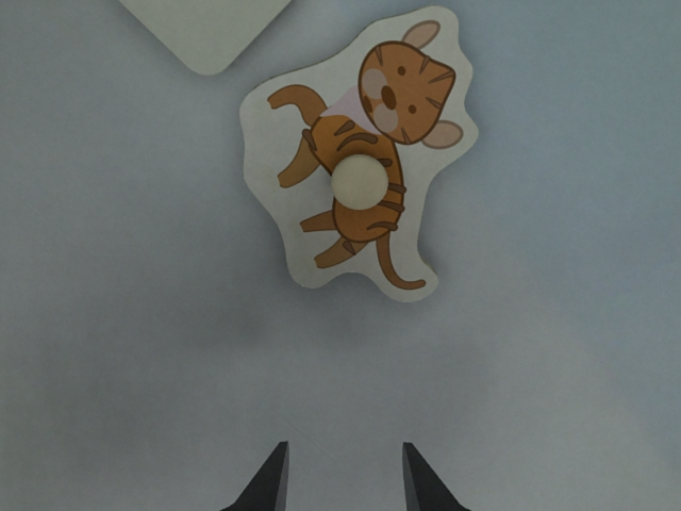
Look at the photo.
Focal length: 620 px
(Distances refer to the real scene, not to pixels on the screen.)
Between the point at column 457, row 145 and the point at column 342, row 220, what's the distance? Straight line: 1.3 inches.
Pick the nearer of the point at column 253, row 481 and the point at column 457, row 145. That would be the point at column 253, row 481.
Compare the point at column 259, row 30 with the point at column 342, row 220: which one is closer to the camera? The point at column 259, row 30.
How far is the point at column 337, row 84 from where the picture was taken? Around 5.4 inches.
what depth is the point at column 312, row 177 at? The camera is 5.8 inches from the point at column 312, row 177.
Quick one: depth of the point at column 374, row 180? The camera is 5.4 inches from the point at column 374, row 180.
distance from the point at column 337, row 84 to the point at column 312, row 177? My estimate is 0.9 inches.
